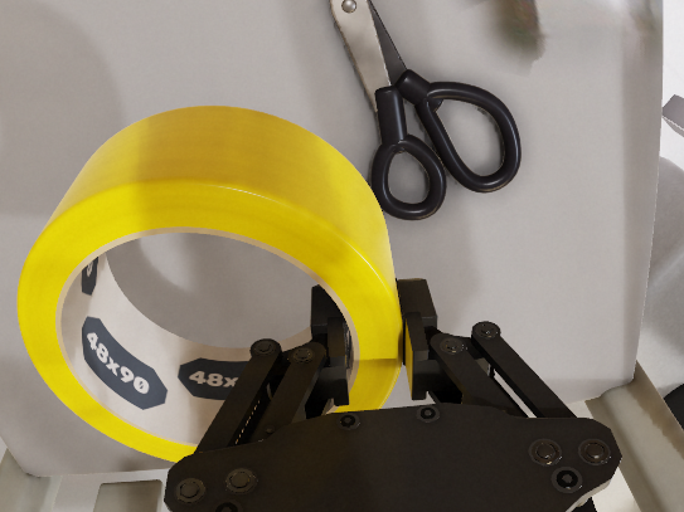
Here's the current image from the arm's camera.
**Guess how far the surface at (397, 55) is from the lens. Give it in m. No need to be exact. Digits only.**
0.26

**Compare the depth of the surface at (176, 10) and the yellow tape roll at (86, 341). Which is farther?**
surface at (176, 10)

**Estimate the camera's range to the scissors at (384, 76). Give it in m. No need to be exact. Digits only.**
0.27

**please estimate depth for the surface at (428, 320)
Give it in m. No need to be exact. Digits only.**
0.16

